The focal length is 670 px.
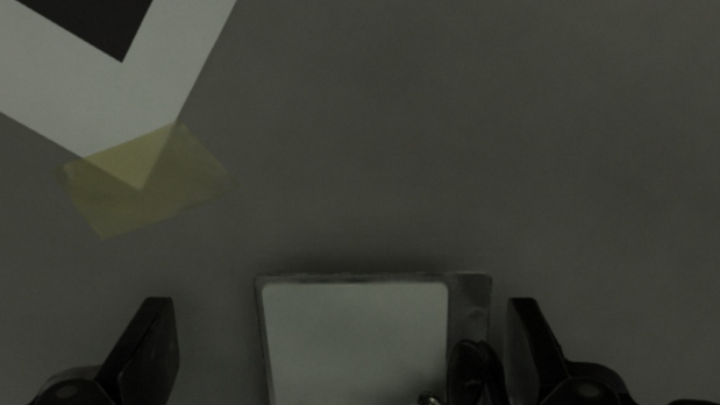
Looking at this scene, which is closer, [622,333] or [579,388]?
[579,388]

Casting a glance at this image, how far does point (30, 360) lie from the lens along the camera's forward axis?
224 mm

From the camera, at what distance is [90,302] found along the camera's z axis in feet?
0.704

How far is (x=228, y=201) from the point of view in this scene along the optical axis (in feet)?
0.657

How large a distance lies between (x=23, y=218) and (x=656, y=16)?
0.626 feet

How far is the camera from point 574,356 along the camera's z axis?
21.3 cm

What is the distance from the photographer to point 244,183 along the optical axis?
0.649 feet

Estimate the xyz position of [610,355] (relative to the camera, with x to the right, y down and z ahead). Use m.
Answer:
(0.080, 0.049, 0.213)

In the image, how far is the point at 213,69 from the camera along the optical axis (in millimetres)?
186

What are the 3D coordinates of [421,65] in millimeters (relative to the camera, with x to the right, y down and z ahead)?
(17, -38, 183)

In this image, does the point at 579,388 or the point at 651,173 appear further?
the point at 651,173

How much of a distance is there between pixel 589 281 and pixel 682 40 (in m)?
0.074

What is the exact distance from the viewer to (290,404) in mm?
214

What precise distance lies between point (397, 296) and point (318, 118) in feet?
0.183

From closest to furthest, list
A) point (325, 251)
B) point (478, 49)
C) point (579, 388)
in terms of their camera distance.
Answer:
point (579, 388) → point (478, 49) → point (325, 251)

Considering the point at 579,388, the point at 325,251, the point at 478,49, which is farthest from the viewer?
the point at 325,251

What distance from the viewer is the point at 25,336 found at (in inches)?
8.68

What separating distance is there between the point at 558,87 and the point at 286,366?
115 mm

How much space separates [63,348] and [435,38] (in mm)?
155

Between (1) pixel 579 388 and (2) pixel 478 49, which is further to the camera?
(2) pixel 478 49

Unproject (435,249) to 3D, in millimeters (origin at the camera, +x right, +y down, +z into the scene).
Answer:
(23, 14, 202)

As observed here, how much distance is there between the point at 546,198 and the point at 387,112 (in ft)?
0.174

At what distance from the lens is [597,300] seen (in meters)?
0.206
